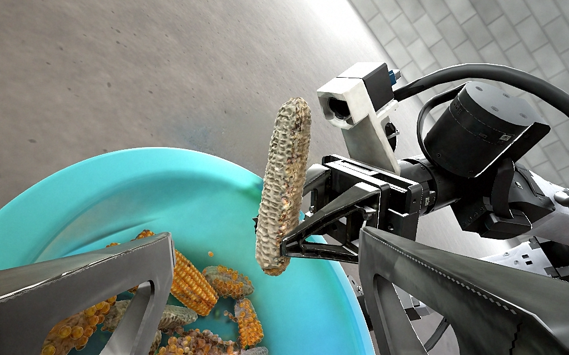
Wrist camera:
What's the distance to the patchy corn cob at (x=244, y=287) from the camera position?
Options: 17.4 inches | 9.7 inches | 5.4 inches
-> 17.4 inches
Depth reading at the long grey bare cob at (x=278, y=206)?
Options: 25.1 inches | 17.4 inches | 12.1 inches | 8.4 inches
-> 8.4 inches
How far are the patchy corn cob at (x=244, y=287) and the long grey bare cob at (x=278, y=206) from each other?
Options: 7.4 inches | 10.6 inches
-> 10.6 inches
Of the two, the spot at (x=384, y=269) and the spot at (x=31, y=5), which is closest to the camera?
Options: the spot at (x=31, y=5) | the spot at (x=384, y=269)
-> the spot at (x=384, y=269)
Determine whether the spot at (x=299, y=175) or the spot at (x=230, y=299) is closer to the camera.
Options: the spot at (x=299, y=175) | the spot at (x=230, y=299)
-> the spot at (x=299, y=175)
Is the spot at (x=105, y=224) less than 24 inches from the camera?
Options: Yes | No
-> Yes
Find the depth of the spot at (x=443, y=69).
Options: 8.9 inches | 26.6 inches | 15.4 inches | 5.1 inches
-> 8.9 inches
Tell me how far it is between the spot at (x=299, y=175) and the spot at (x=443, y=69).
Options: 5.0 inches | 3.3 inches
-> 5.0 inches
